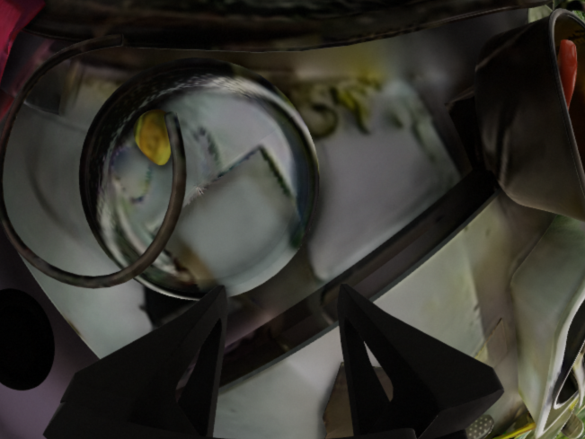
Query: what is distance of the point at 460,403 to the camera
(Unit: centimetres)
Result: 3.6cm
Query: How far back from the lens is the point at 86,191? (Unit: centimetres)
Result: 13.6cm
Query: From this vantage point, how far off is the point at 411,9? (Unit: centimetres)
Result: 9.6cm
